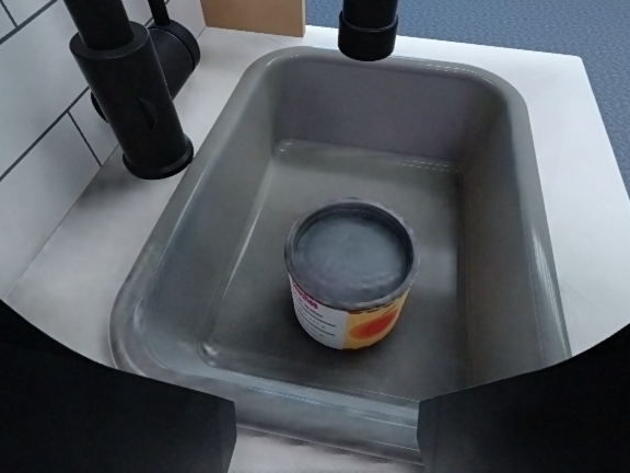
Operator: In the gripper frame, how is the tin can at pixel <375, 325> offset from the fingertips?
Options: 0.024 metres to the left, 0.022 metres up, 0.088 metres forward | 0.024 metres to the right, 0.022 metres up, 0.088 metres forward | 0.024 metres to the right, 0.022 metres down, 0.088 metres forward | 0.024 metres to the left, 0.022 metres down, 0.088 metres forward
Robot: 0.024 metres to the right, 0.022 metres down, 0.088 metres forward
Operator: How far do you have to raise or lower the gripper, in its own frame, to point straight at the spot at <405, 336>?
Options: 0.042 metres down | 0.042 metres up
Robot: 0.042 metres down
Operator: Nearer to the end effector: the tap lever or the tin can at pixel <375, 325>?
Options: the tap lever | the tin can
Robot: the tin can
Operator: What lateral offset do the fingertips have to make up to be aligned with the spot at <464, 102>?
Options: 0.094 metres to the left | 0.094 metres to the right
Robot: 0.094 metres to the right
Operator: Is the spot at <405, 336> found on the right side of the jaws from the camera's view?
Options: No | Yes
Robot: Yes
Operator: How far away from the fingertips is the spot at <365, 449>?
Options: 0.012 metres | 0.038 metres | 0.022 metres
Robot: 0.038 metres
